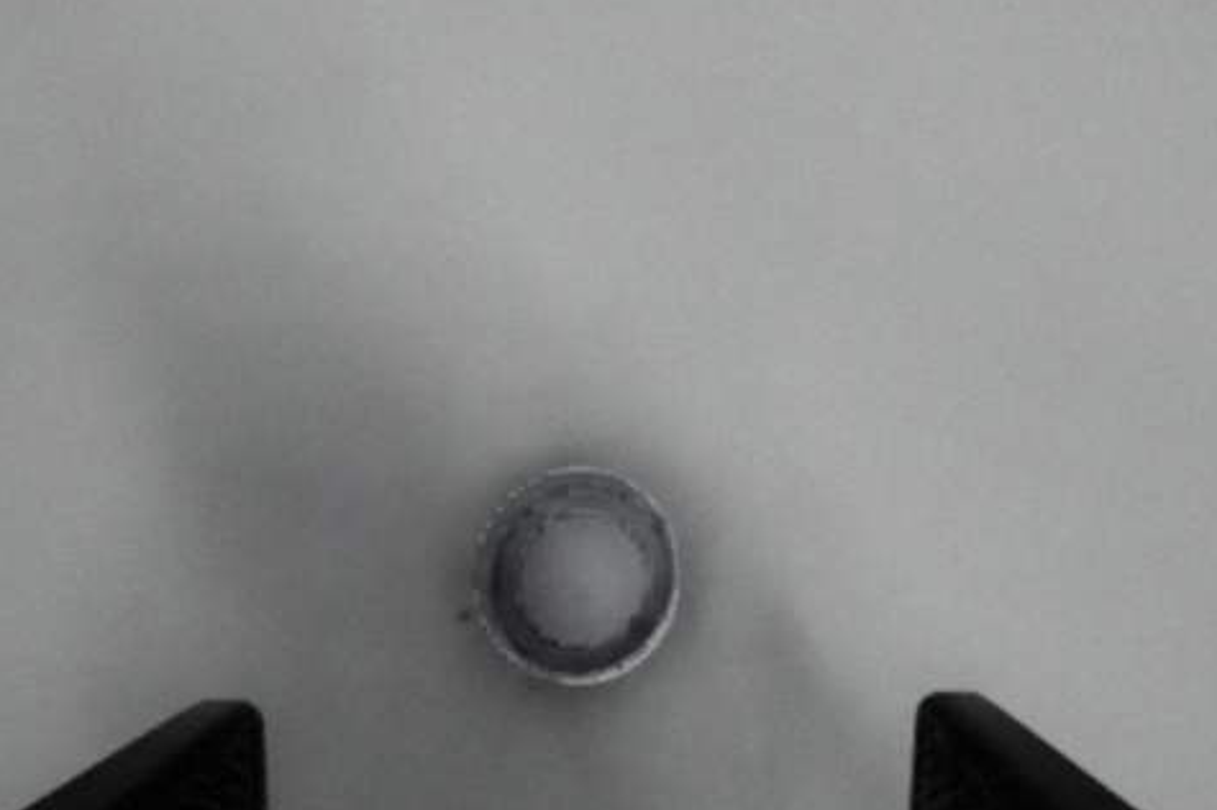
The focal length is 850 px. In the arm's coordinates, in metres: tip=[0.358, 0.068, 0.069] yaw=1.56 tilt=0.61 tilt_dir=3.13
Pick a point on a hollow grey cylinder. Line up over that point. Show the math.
Hollow grey cylinder: at (605, 567)
Where the gripper would land: (610, 768)
Offset right in the picture ≈ 0.000 m
Offset up in the picture ≈ 0.028 m
Picture right, in the arm's axes = (cos(yaw), sin(yaw)) = (cos(1.56), sin(1.56)) = (0.011, 1.000)
Picture up, in the arm's axes = (-sin(yaw), cos(yaw)) = (-1.000, 0.011)
Move = offset right × picture right + offset up × picture up = 0.000 × (0.011, 1.000) + 0.028 × (-1.000, 0.011) = (-0.028, 0.000) m
Target = tip + move = (0.358, 0.068) + (-0.028, 0.000) = (0.330, 0.068) m
Length of the move = √((-0.028)² + 0.000²) = 0.028 m
Already lined up (within 0.02 m)? 0.028 ≥ 0.02, so no
